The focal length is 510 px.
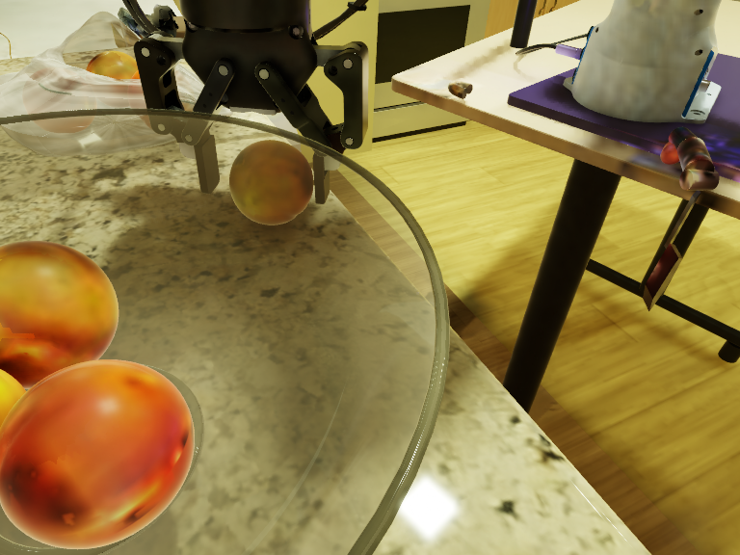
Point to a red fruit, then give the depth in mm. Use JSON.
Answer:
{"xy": [74, 445], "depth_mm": 153}

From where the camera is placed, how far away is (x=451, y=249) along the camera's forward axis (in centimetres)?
193.6

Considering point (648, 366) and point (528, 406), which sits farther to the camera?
point (648, 366)

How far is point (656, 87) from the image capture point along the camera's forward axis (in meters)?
0.625

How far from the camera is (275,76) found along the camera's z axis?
11.89 inches

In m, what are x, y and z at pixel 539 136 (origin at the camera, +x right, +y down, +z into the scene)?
(0.211, -0.177, 0.652)

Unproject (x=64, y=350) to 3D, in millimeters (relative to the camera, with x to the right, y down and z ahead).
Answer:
(-127, 30, 209)

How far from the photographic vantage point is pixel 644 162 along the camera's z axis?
58.9 centimetres

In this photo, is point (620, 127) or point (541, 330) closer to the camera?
point (620, 127)

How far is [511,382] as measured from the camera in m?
1.051

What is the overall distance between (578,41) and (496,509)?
0.988 m

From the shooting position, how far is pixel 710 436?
1348 millimetres

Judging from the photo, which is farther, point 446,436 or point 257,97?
point 257,97

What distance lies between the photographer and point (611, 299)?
1.751 metres

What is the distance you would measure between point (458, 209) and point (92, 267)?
6.602ft

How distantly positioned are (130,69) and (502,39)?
709 millimetres

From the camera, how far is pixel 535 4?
0.890 metres

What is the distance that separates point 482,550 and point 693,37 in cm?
63.1
